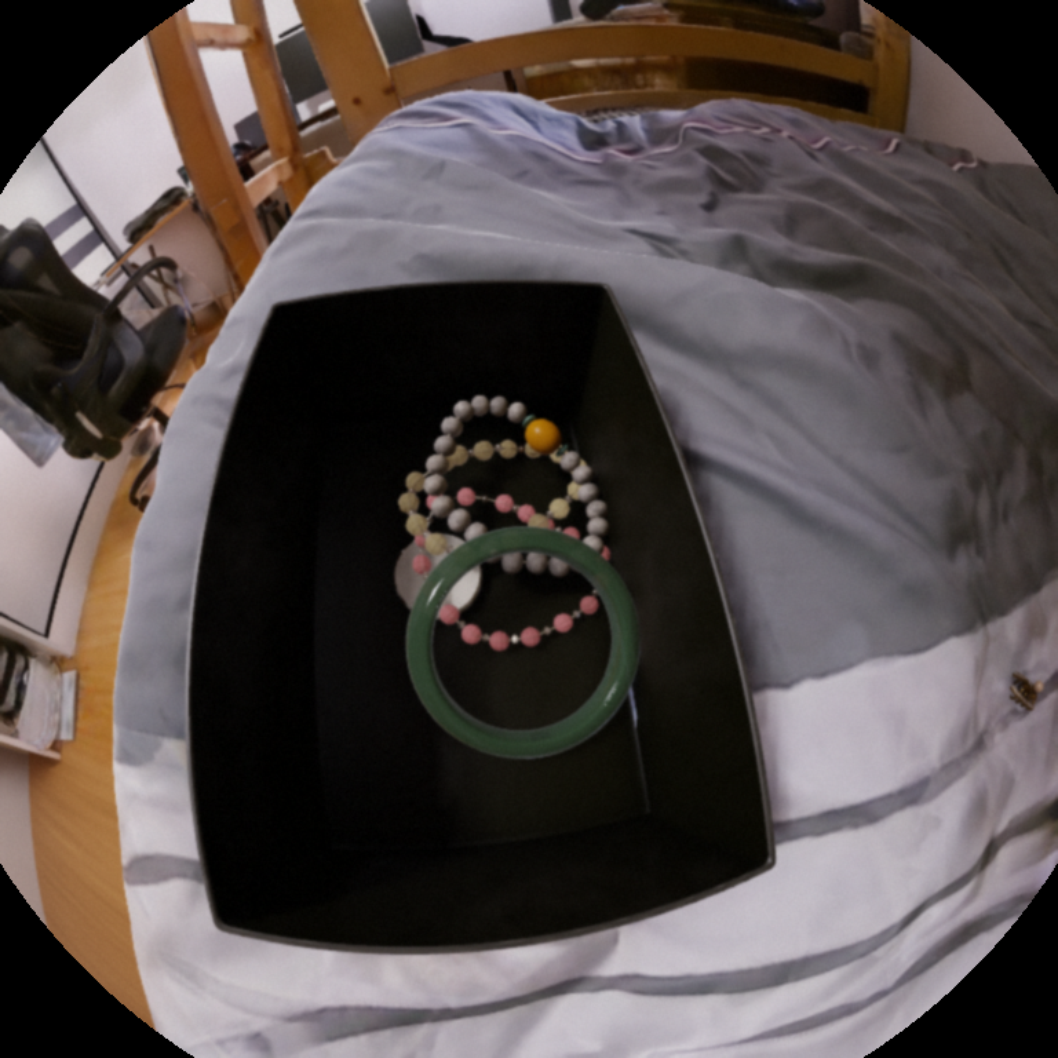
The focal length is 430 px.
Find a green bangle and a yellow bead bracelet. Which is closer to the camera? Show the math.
Green bangle: at (583, 561), depth: about 13.2 cm
Yellow bead bracelet: at (416, 482), depth: about 15.6 cm
Comparison: 13.2 < 15.6
Closer: green bangle
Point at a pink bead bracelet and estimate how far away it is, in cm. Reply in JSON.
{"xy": [445, 615], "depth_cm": 13.8}
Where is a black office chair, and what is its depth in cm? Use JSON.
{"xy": [105, 354], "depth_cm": 67.5}
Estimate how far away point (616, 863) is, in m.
0.087
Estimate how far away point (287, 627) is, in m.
0.122
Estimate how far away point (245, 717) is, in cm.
8.6
